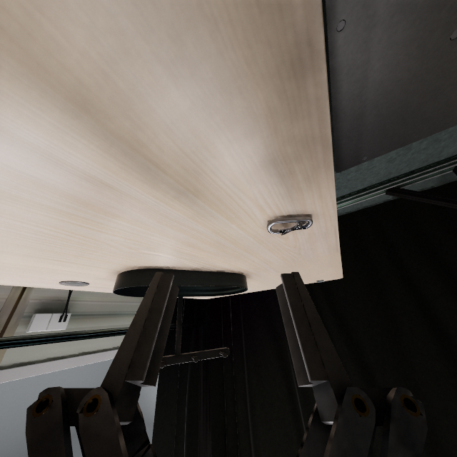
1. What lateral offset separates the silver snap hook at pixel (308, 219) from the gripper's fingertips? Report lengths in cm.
8.5 right
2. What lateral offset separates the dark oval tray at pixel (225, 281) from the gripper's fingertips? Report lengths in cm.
0.6 left
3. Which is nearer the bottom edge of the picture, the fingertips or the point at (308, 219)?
the fingertips
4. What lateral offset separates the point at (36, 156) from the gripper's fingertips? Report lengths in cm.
11.2 left
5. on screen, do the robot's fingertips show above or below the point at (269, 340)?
above
